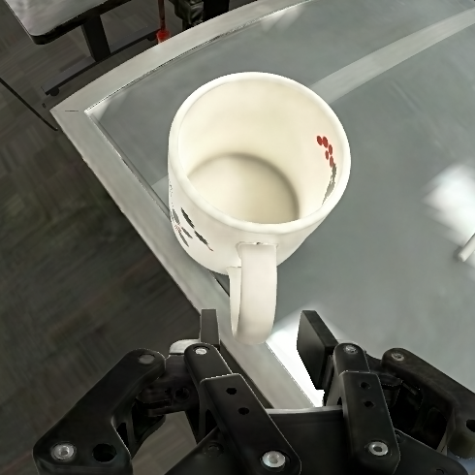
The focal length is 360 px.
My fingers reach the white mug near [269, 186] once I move 1.0 inches to the right, 2.3 inches up and 4.4 inches forward.
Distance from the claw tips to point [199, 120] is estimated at 4.5 inches.
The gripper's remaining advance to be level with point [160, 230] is 4.0 inches.
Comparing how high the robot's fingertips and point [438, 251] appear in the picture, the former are lower.
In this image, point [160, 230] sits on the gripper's left.
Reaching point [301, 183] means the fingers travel 1.7 inches to the right, 2.5 inches up and 3.5 inches forward.
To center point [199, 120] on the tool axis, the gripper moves 1.1 inches to the left and 3.9 inches up.
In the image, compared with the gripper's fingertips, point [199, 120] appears higher.
